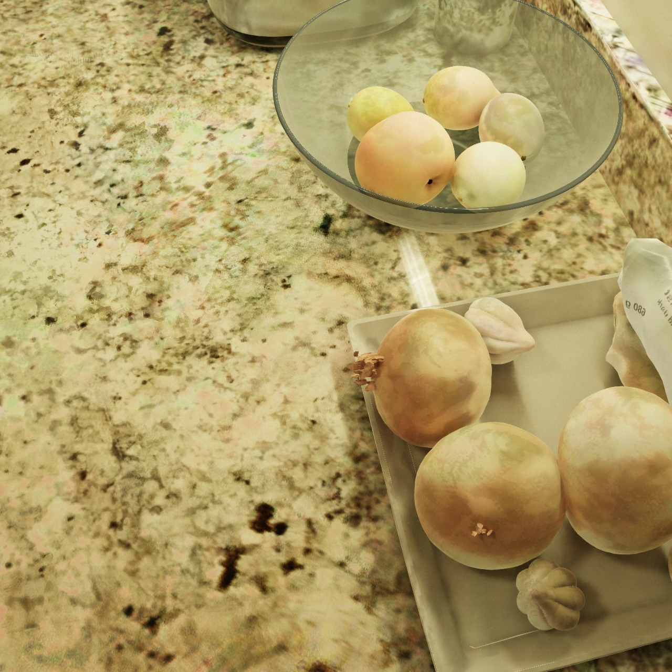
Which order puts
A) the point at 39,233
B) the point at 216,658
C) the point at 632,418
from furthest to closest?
the point at 39,233
the point at 216,658
the point at 632,418

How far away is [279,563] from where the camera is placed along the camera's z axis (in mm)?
512

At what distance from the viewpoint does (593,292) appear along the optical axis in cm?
60.9

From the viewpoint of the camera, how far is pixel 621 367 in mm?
555

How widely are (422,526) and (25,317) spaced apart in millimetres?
371

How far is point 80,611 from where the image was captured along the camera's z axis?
49.5 cm

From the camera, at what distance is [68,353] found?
60.5 centimetres

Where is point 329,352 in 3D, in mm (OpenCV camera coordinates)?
(-5, 13, 605)

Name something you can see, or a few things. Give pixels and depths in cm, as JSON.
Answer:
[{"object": "garlic bulb", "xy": [557, 603], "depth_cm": 44.1}, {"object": "pale round fruit", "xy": [498, 175], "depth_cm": 60.9}, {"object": "onion", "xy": [516, 489], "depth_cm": 44.1}]

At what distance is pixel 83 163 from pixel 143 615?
435 mm

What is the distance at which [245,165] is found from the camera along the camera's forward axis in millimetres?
723

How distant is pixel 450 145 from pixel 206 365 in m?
0.269

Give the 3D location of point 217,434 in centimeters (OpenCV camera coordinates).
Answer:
(-8.9, 7.4, 56.5)

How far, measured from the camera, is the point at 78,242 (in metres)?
0.670

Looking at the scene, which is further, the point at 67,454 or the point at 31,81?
the point at 31,81

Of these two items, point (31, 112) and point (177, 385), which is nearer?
point (177, 385)

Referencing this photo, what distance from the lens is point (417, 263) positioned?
2.153 feet

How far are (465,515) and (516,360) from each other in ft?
0.608
